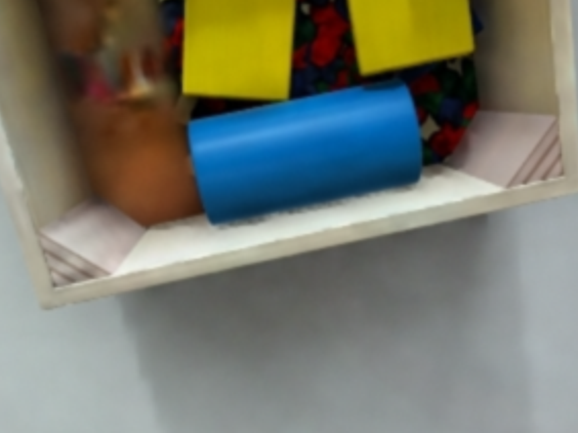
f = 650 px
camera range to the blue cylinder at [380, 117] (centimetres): 16.8
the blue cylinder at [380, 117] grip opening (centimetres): 2.8
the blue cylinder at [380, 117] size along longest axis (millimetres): 60
